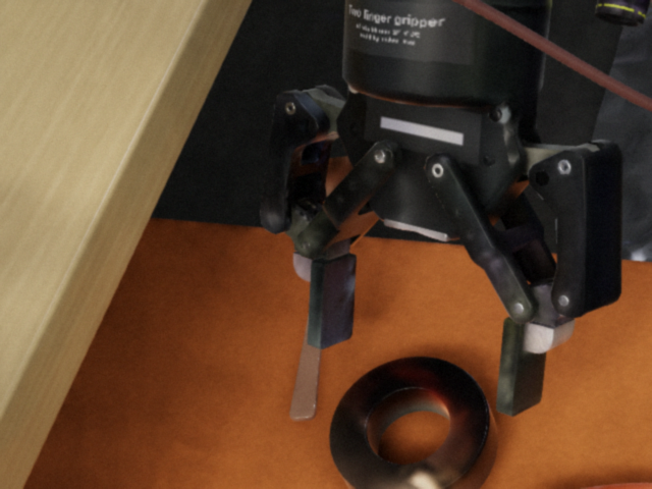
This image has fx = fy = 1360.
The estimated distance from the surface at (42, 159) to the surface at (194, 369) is 6.0 in.
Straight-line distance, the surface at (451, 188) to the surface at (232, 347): 6.7 in.
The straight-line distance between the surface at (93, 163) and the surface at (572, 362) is 8.4 in.
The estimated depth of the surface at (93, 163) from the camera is 19.3 in.
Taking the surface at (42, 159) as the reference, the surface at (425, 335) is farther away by 3.6 in.
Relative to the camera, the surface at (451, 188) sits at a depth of 19.2 in.
